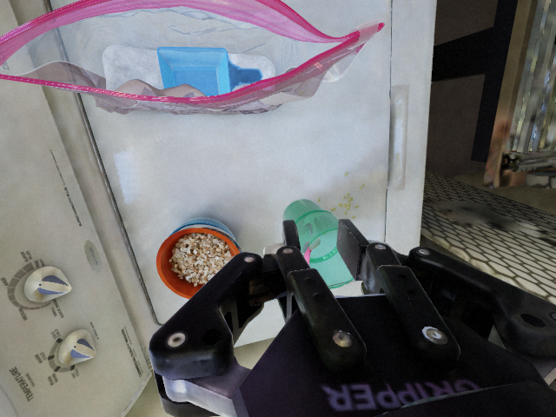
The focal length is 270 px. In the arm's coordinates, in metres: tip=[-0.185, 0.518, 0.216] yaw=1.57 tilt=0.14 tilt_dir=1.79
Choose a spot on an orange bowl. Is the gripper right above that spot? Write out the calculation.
Orange bowl: at (169, 280)
Spot straight below the gripper: (259, 166)
Gap right in the image ~ -0.138 m
Gap up in the image ~ -0.141 m
Image right, in the arm's axes = (cos(yaw), sin(yaw)) = (cos(1.57), sin(1.57)) = (0.001, 1.000)
Image up, in the arm's axes = (-sin(yaw), cos(yaw)) = (-1.000, 0.001)
Move = gap right * image right + gap up * image up = -0.138 * (0.001, 1.000) + (-0.141) * (-1.000, 0.001) = (0.141, -0.138) m
Goal = tip + move = (-0.185, 0.518) + (0.141, -0.138) = (-0.044, 0.380) m
Distance to move = sqrt(0.141**2 + (-0.138)**2) = 0.197 m
Lined up (within 0.02 m)? 0.197 >= 0.02, so no
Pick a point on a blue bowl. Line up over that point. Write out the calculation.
Blue bowl: at (208, 222)
Spot straight below the gripper: (259, 166)
Gap right in the image ~ -0.080 m
Gap up in the image ~ -0.070 m
Image right, in the arm's axes = (cos(yaw), sin(yaw)) = (cos(1.57), sin(1.57)) = (0.001, 1.000)
Image up, in the arm's axes = (-sin(yaw), cos(yaw)) = (-1.000, 0.001)
Move = gap right * image right + gap up * image up = -0.080 * (0.001, 1.000) + (-0.070) * (-1.000, 0.001) = (0.070, -0.080) m
Goal = tip + move = (-0.185, 0.518) + (0.070, -0.080) = (-0.115, 0.438) m
Distance to move = sqrt(0.070**2 + (-0.080)**2) = 0.106 m
Lined up already (within 0.02 m)? 0.106 >= 0.02, so no
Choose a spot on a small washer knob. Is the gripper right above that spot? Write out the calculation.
Small washer knob: at (88, 348)
Spot straight below the gripper: (259, 166)
Gap right in the image ~ -0.237 m
Gap up in the image ~ -0.203 m
Image right, in the arm's axes = (cos(yaw), sin(yaw)) = (cos(1.57), sin(1.57)) = (0.001, 1.000)
Image up, in the arm's axes = (-sin(yaw), cos(yaw)) = (-1.000, 0.001)
Move = gap right * image right + gap up * image up = -0.237 * (0.001, 1.000) + (-0.203) * (-1.000, 0.001) = (0.203, -0.237) m
Goal = tip + move = (-0.185, 0.518) + (0.203, -0.237) = (0.018, 0.281) m
Distance to move = sqrt(0.203**2 + (-0.237)**2) = 0.312 m
Lined up (within 0.02 m)? 0.312 >= 0.02, so no
